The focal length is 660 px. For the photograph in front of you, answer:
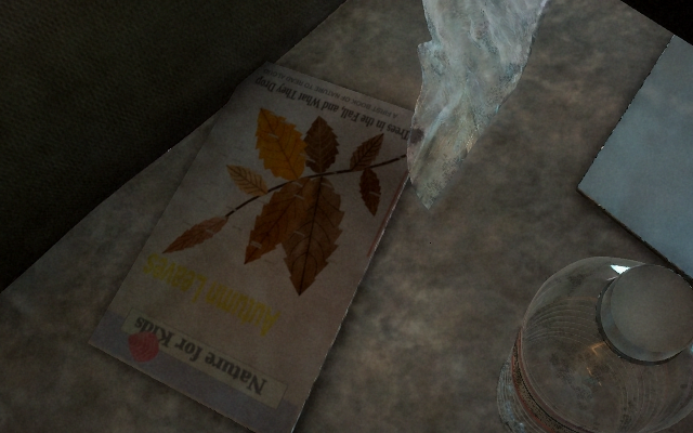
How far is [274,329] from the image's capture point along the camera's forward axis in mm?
405

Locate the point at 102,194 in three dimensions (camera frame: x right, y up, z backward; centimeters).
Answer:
(-17.0, 1.5, -45.7)

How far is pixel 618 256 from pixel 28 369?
1.246 feet

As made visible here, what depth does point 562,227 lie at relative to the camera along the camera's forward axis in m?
0.414

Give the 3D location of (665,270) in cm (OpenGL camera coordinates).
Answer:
(9.8, -1.6, -20.1)

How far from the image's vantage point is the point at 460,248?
41.7 centimetres

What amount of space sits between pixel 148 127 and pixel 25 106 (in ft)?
0.261

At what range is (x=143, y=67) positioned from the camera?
408mm

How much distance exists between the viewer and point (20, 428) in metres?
0.408

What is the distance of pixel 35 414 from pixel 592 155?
39.3 centimetres

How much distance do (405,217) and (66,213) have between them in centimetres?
22.7

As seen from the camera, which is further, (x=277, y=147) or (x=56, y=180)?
(x=277, y=147)

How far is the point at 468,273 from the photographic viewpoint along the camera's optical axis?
0.410 meters

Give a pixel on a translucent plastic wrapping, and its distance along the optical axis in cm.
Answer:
(467, 35), 42.9 cm

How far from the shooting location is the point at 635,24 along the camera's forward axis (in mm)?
466

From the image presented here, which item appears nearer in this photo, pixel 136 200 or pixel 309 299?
pixel 309 299

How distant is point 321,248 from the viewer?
0.423 m

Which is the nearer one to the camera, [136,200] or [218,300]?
[218,300]
